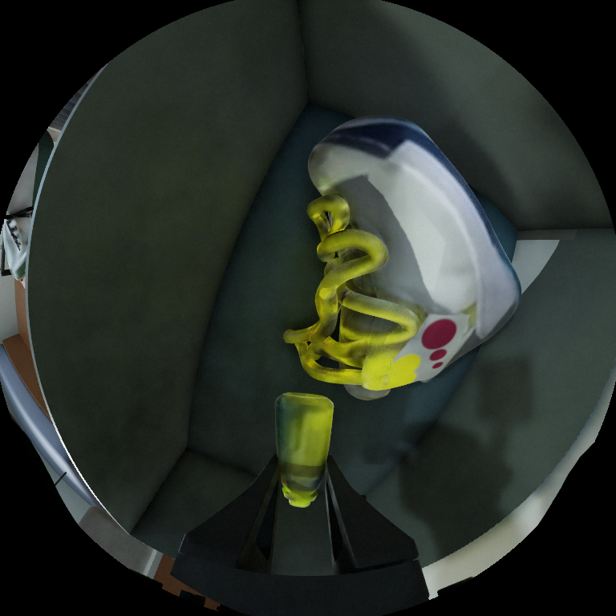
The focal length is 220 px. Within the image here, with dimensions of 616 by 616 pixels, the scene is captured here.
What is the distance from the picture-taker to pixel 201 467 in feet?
0.50

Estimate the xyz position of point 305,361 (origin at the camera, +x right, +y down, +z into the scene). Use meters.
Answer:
(-0.002, 0.029, 0.116)

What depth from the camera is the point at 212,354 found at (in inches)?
5.65

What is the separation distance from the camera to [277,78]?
0.06 m

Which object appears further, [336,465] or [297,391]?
[297,391]

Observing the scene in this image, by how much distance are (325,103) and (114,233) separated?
0.15 meters

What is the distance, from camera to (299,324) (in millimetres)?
139

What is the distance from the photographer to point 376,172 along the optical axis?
6.5 centimetres

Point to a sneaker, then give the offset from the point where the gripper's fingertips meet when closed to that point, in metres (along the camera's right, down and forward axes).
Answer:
(416, 248), offset (0.045, -0.111, -0.030)

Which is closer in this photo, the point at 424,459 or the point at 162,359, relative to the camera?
the point at 162,359

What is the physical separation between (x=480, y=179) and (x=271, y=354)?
0.20 m

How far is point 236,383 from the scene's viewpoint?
14.8 cm

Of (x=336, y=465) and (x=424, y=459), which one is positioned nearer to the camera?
(x=336, y=465)

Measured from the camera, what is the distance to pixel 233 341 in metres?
0.14

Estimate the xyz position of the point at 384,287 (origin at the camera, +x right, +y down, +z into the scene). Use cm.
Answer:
(3.1, -0.8, 8.5)

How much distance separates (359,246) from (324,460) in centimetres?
10.4

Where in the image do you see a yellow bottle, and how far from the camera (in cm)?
[310,444], 9.1 cm

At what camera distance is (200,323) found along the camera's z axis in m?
0.12

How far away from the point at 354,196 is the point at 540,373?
15.4 cm
